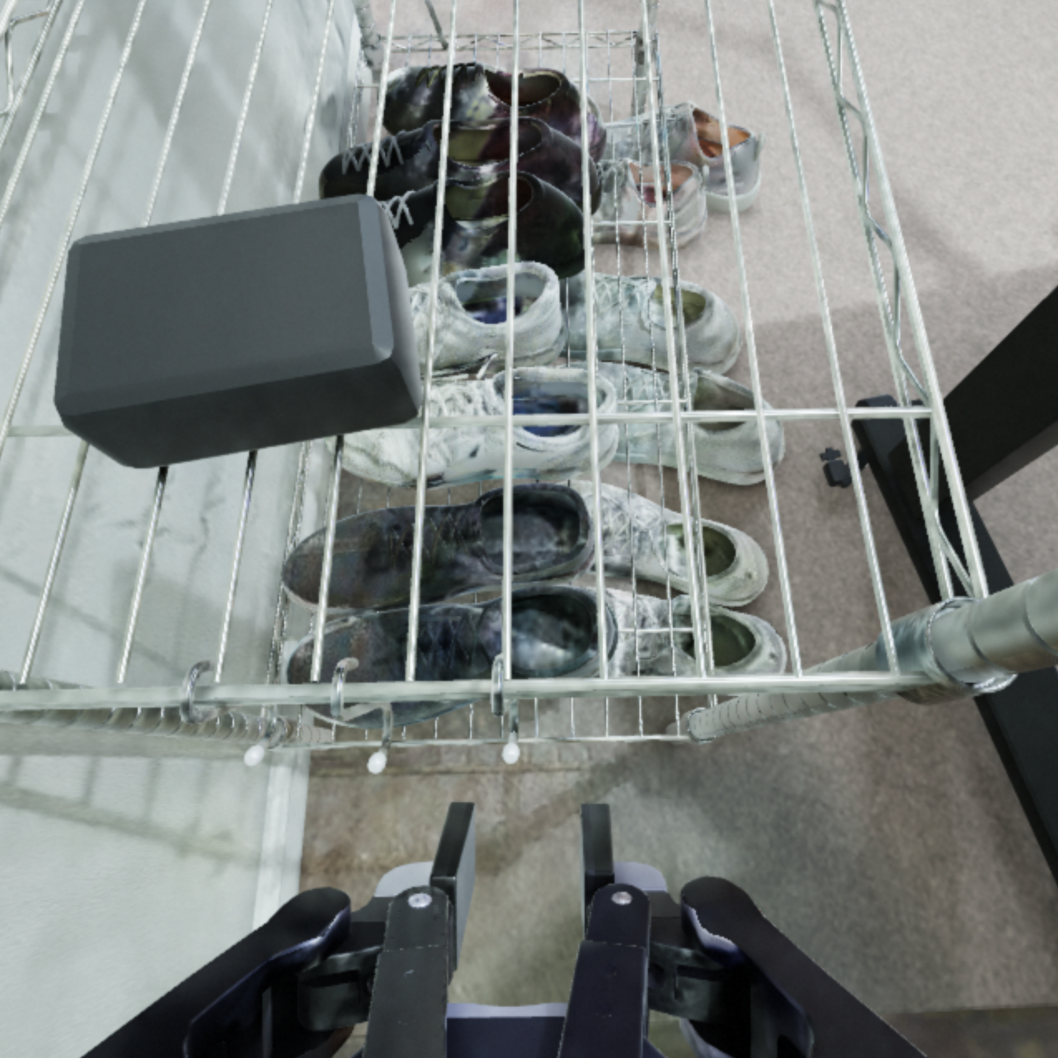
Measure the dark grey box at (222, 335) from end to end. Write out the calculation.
Real size ≈ 10.5 cm
Edges: (56, 361), (410, 307)
Size in pixels = sqrt((410 - 56)^2 + (361 - 307)^2) = 358 px
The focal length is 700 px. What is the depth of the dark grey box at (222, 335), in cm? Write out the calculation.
Distance from the camera = focal length * real size / size in pixels = 700 * 10.5 / 358 = 20.5 cm
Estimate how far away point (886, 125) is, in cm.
109.6
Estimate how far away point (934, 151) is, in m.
1.074
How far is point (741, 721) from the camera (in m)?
0.450
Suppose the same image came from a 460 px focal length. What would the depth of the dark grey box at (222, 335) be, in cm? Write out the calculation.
Distance from the camera = focal length * real size / size in pixels = 460 * 10.5 / 358 = 13.5 cm
